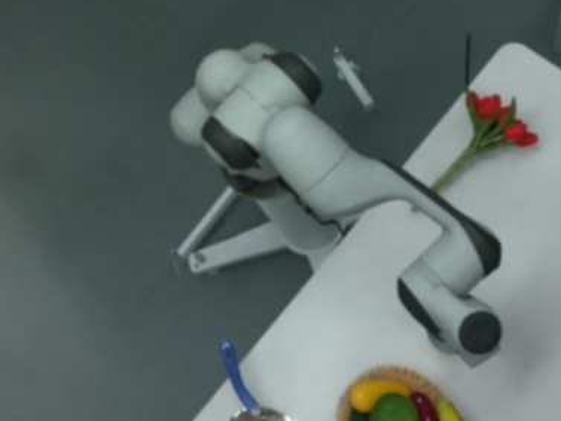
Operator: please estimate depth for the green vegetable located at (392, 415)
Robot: 1.8 meters
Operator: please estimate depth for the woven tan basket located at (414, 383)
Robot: 1.8 meters
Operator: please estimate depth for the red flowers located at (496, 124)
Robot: 1.9 meters
